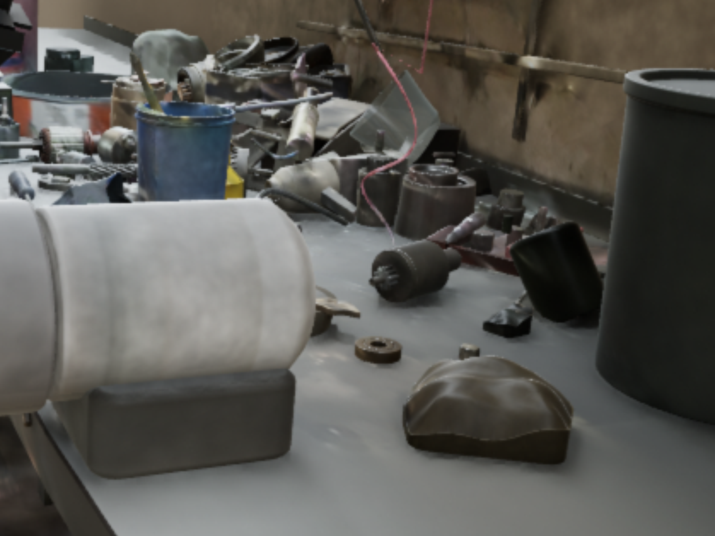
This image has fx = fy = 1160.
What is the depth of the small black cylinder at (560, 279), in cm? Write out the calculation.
True size ≈ 9.1 cm
Edge pixels: (540, 230), (576, 317)
Size in the image = √((576 − 540)² + (317 − 230)²) = 94 px
Distance from the camera = focal length × true size ÷ size in the image = 1160 × 9.1 ÷ 94 = 112.3 cm
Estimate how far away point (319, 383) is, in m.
0.956
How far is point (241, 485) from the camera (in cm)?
77.5
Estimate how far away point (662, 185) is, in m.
0.904
